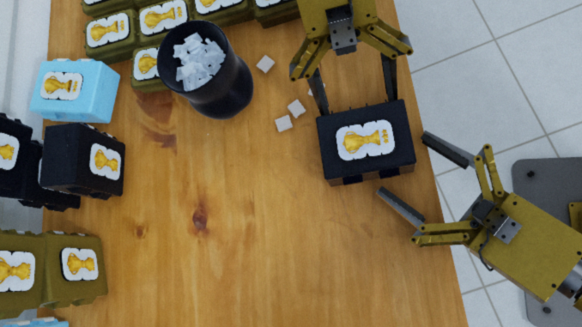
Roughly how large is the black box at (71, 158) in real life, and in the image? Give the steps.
Actual span ≈ 12.5 cm
Opposite edges: (42, 155), (124, 165)
Span in the image = √((124 − 42)² + (165 − 155)²) = 83 px
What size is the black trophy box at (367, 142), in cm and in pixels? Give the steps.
Actual span ≈ 11.9 cm
Opposite edges: (320, 151), (411, 134)
Span in the image = √((411 − 320)² + (151 − 134)²) = 93 px
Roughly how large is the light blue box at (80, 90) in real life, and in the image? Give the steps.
Actual span ≈ 12.8 cm
Opposite edges: (34, 88), (116, 92)
Span in the image = √((116 − 34)² + (92 − 88)²) = 82 px
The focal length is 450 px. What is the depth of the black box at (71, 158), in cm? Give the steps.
Distance = focal length × actual span / span in the image = 450 × 12.5 / 83 = 67.8 cm
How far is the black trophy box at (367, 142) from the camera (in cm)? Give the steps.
Distance = focal length × actual span / span in the image = 450 × 11.9 / 93 = 57.6 cm
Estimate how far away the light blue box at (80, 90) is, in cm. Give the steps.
Distance = focal length × actual span / span in the image = 450 × 12.8 / 82 = 70.2 cm
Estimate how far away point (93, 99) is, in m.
0.71
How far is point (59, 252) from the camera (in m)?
0.61
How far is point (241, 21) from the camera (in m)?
0.73
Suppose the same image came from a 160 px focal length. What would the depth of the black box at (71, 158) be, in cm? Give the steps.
Distance = focal length × actual span / span in the image = 160 × 12.5 / 83 = 24.1 cm
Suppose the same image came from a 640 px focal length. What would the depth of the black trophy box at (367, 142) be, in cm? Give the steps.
Distance = focal length × actual span / span in the image = 640 × 11.9 / 93 = 81.9 cm
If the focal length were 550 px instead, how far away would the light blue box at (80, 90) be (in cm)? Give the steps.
Distance = focal length × actual span / span in the image = 550 × 12.8 / 82 = 85.9 cm
